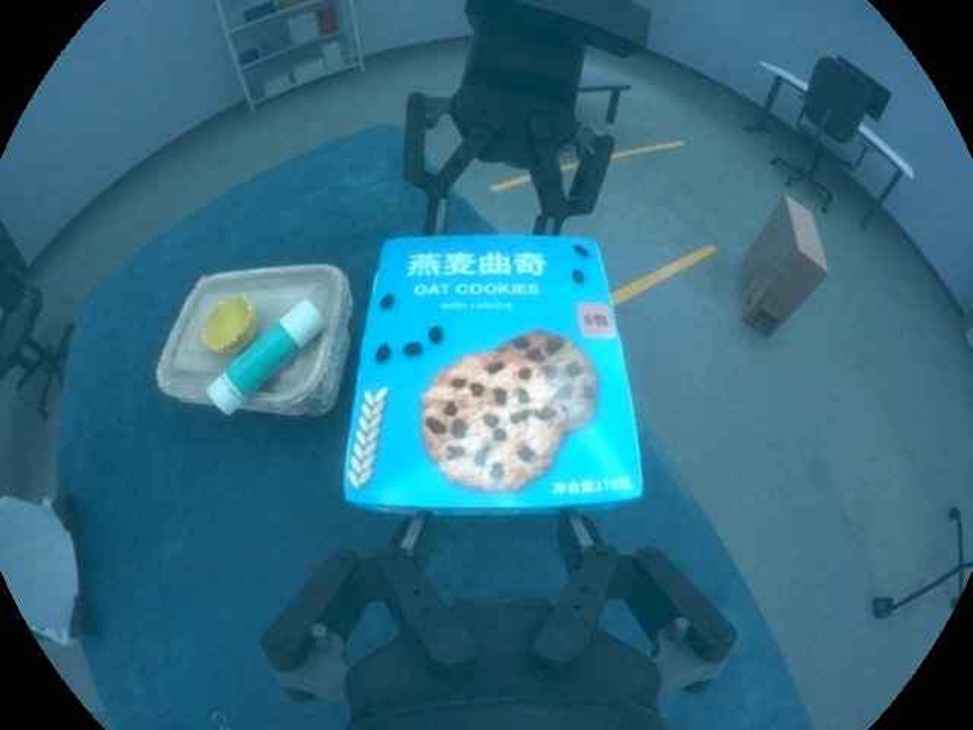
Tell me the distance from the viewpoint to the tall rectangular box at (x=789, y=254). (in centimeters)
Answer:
I'd estimate 91.3 cm.
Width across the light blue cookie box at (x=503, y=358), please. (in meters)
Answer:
roughly 0.131 m
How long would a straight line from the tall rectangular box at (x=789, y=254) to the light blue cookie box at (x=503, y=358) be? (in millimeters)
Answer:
Estimated: 1335 mm.
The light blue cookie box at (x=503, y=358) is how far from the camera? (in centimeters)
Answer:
Roughly 17.5 cm from the viewpoint.
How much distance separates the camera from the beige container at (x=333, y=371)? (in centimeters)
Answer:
24.4 cm or so.
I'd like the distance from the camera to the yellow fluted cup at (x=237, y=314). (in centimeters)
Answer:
About 22.7 cm.
